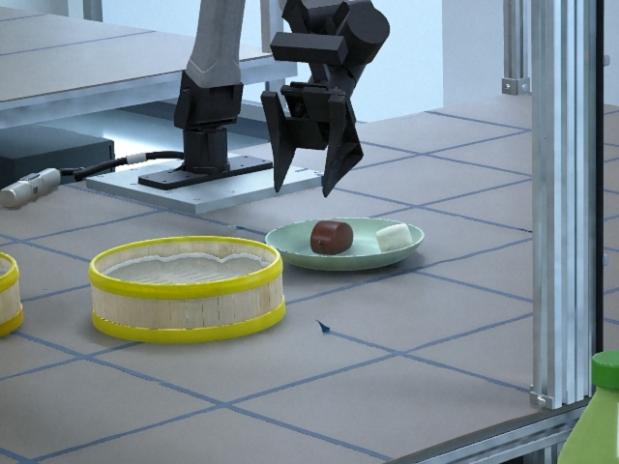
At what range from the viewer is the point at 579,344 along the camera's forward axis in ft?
7.47

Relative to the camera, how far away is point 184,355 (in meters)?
2.48

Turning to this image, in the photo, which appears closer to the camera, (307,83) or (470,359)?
(470,359)

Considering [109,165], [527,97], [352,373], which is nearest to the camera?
[352,373]

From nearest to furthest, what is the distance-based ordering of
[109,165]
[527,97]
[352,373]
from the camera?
[352,373], [109,165], [527,97]

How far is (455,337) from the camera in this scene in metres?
2.52

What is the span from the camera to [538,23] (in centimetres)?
219.1

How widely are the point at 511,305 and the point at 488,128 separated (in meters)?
1.03

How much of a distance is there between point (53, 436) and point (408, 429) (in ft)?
1.13

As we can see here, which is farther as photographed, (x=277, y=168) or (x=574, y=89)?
(x=277, y=168)

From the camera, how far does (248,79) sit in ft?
14.18

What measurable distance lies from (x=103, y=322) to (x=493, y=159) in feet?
3.26

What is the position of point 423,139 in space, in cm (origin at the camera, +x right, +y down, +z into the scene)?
(17.6, -14.3, 356.2)

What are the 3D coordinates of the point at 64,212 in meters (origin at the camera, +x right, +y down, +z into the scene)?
(-0.337, -0.027, 3.155)

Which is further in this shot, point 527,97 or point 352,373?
point 527,97

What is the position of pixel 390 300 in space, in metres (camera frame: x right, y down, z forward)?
(0.094, 0.079, 2.673)

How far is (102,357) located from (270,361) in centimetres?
18.5

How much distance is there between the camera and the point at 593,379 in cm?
159.2

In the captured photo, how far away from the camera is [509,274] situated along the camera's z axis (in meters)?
2.77

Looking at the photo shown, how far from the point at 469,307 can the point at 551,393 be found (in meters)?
0.38

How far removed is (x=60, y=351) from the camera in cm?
251.0

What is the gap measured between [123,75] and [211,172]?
0.99 meters

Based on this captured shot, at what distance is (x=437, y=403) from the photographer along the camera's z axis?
2.30 m
